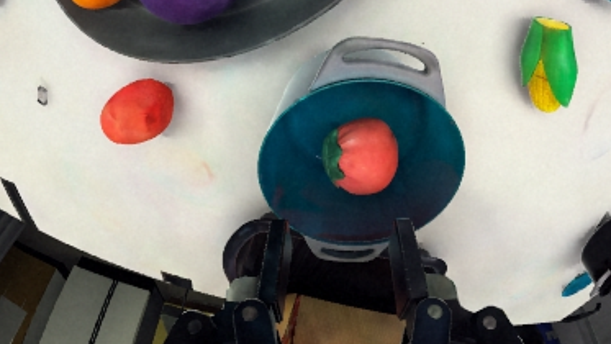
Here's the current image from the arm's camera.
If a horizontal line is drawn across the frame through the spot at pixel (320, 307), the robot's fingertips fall above it.
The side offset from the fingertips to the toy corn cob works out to 5.5 inches right.
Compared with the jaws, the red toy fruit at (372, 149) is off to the right.
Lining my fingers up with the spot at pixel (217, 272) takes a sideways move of 6.3 inches left.
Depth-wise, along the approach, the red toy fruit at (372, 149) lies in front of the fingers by 2.8 inches.
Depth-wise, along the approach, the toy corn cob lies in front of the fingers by 3.5 inches.
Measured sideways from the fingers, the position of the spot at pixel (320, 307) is 0.7 inches left.
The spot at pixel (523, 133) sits 8.2 inches from the gripper's fingertips.
